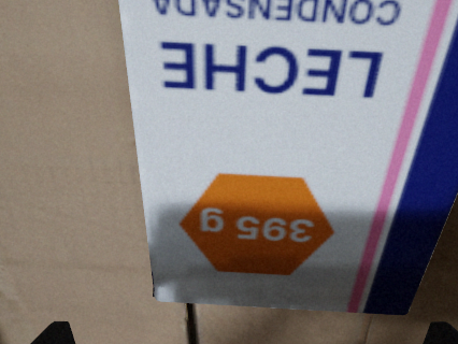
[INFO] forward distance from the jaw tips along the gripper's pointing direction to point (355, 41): 12 mm
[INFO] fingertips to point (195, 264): 21 mm
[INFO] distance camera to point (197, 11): 78 mm
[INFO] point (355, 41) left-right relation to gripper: right
